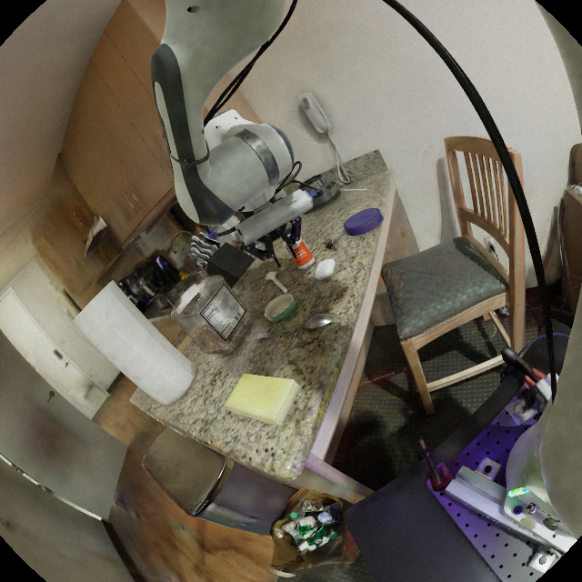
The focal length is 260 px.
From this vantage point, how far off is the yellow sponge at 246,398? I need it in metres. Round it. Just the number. 0.38
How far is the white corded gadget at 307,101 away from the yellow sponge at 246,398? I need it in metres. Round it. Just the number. 1.13
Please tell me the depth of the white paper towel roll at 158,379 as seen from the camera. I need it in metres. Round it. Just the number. 0.49
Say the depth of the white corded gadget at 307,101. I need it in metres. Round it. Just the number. 0.92
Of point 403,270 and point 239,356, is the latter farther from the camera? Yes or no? no
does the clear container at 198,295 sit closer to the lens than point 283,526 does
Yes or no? yes
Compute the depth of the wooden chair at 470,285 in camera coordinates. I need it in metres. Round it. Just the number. 0.73
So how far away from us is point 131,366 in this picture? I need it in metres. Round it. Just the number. 0.46
